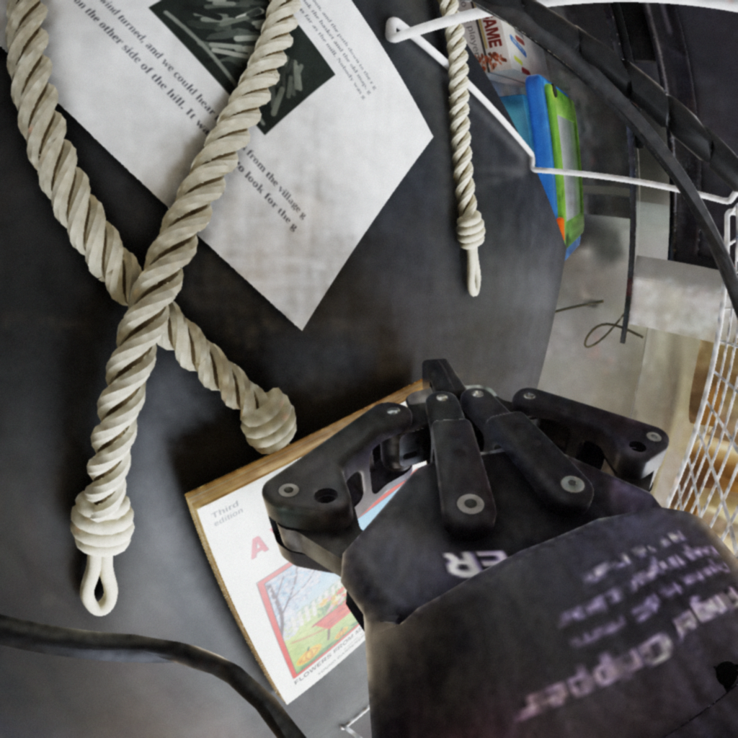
[request] How far from the camera would you say the white wire shelf rack at [690, 445] is in m?
[reply] Measured from the camera, the white wire shelf rack at [690, 445] is 0.223 m away.
[request] Which of the spot at pixel [166, 578] and the spot at pixel [6, 556] is at the front, depth-wise?
[reply] In this photo, of the spot at pixel [166, 578] and the spot at pixel [6, 556], the one closer to the camera is the spot at pixel [6, 556].
[request] Of the spot at pixel [486, 269] and the beige rope at [150, 294], which one is farther from the camera?
[reply] When the beige rope at [150, 294] and the spot at pixel [486, 269] are compared by camera distance, the farther is the spot at pixel [486, 269].
[request] The white wire shelf rack at [690, 445] to the beige rope at [150, 294], how far in m?
[reply] The distance from the white wire shelf rack at [690, 445] to the beige rope at [150, 294] is 0.373 m.
[request] Measure how far the spot at pixel [6, 556] and the spot at pixel [287, 92] are from each other. Give it in m.
[reply] The direct distance between the spot at pixel [6, 556] and the spot at pixel [287, 92] works out to 0.179 m.
[request] Compare the spot at pixel [318, 548] with the spot at pixel [322, 397]: which one is closer to the camera?
[reply] Of the spot at pixel [318, 548] and the spot at pixel [322, 397], the one in front from the camera's view is the spot at pixel [318, 548].
